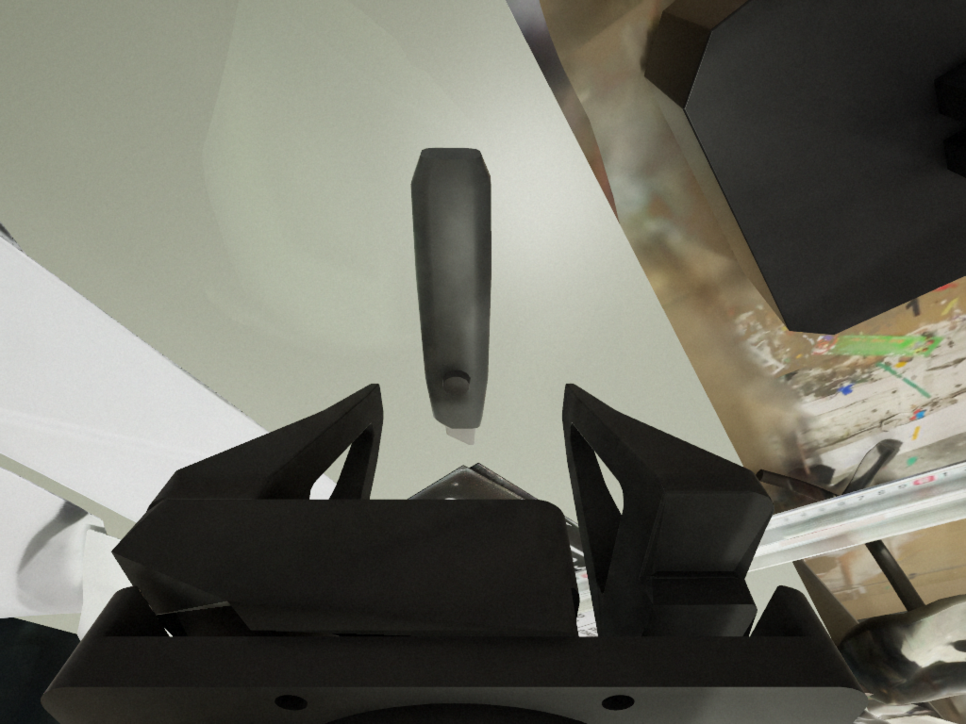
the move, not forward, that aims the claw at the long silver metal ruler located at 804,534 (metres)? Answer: right: 0.195, down: 0.140
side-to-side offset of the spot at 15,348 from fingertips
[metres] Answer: left: 0.198
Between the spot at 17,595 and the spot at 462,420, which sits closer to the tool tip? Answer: spot at 462,420
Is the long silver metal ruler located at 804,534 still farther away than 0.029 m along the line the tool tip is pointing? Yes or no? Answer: Yes.
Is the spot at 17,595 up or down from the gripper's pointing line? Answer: down
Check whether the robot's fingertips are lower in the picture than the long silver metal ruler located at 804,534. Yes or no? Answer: No.
